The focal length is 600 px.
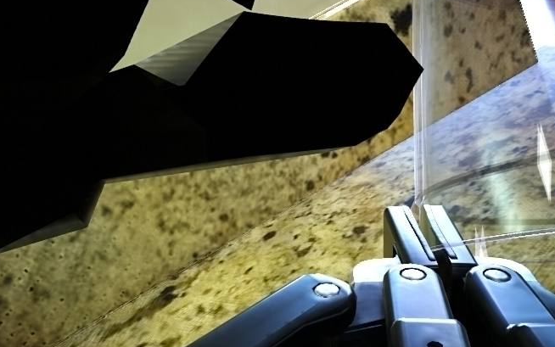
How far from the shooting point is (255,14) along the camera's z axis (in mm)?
17

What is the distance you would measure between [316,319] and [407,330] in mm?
19

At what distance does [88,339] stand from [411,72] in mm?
399

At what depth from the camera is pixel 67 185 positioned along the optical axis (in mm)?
19

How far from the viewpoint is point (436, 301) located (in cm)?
11.2

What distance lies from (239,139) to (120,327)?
0.38m

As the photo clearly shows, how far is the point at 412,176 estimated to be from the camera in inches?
14.61

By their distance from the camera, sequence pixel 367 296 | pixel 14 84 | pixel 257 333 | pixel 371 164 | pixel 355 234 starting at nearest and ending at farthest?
1. pixel 14 84
2. pixel 257 333
3. pixel 367 296
4. pixel 355 234
5. pixel 371 164

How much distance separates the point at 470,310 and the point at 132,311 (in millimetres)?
301

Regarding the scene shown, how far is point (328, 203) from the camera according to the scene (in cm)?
39.2

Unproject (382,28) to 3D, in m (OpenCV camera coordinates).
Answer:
(0.003, -0.004, 0.017)

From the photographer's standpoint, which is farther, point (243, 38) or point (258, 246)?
point (258, 246)

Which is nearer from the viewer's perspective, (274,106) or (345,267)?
(274,106)

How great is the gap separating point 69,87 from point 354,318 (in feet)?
0.35

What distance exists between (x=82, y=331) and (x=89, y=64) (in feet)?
1.34

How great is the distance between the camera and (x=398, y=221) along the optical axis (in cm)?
15.3

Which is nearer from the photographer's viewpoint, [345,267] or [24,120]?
[24,120]

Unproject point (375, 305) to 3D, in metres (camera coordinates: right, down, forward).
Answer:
(0.020, 0.027, 0.122)

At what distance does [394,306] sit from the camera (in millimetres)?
110

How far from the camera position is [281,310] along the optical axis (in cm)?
11.0

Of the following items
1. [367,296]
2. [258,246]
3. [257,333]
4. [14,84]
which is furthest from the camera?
[258,246]

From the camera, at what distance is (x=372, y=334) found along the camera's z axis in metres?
0.12

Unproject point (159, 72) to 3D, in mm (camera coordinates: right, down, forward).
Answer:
(-4, -3, 19)
